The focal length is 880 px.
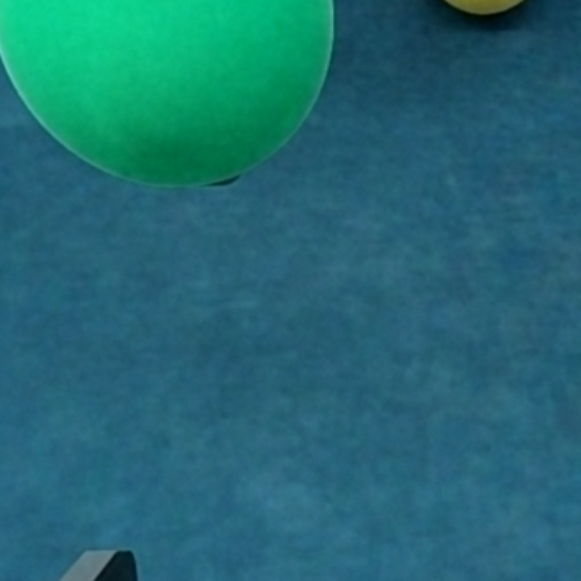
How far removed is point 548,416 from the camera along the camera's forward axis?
1.042 ft

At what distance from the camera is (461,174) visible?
38.8 centimetres

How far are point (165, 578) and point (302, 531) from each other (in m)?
0.048

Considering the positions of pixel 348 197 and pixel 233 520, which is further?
pixel 348 197

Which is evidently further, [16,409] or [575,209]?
[575,209]

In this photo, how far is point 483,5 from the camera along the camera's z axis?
423 mm

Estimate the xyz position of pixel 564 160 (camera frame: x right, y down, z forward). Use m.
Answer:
(0.122, -0.058, 0.390)

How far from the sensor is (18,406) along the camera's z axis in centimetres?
33.3

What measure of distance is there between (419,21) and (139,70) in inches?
12.67

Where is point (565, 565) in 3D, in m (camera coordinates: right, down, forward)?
(0.093, 0.093, 0.285)

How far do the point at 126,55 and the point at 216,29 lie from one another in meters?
0.015

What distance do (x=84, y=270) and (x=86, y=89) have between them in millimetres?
219

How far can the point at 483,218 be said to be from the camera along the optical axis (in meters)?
0.373

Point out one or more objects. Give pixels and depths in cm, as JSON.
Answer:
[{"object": "green ball", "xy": [229, 99], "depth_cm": 15.7}]

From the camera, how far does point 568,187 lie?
14.98 inches

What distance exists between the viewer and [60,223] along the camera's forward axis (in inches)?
15.06

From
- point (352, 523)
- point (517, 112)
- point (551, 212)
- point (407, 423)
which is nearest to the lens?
point (352, 523)

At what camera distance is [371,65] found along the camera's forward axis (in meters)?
0.429
